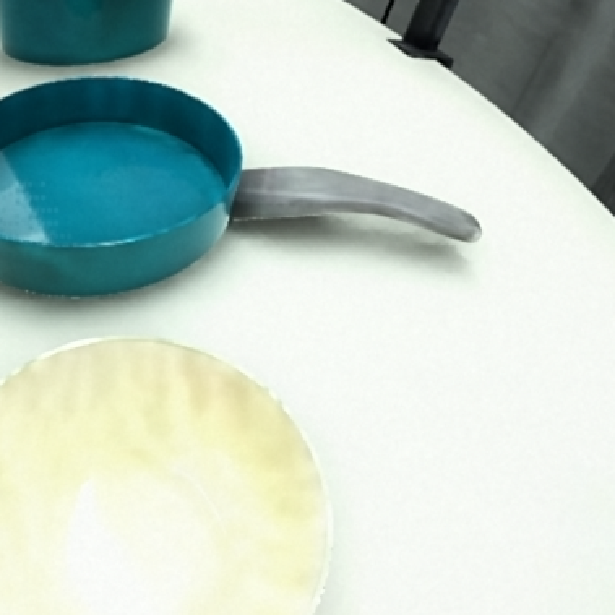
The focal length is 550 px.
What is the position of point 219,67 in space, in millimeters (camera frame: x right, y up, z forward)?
(-45, 142, 301)

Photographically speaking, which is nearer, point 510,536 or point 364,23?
point 510,536

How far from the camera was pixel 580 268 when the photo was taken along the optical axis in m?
0.261

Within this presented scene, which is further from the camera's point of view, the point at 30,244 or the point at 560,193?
the point at 560,193

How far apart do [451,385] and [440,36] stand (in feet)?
1.030

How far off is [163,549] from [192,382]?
0.139 ft

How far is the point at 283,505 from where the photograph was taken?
0.383 ft

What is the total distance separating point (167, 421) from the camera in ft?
0.427

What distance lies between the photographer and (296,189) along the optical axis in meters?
0.203

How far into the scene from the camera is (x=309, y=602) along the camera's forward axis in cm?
9.1

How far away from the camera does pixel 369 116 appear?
298 millimetres

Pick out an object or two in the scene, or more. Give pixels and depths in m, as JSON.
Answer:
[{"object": "teal frying pan", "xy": [81, 218], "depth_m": 0.194}, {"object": "cream bowl", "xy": [98, 588], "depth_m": 0.111}]

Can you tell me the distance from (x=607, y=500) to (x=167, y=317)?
0.171m

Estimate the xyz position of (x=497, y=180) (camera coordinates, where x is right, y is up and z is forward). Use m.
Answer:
(0.105, 0.072, 0.290)

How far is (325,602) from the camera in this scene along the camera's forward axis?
0.131 m

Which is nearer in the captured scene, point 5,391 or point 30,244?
point 5,391

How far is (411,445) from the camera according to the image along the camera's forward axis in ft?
0.555

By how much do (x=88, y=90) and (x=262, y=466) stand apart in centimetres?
19.0
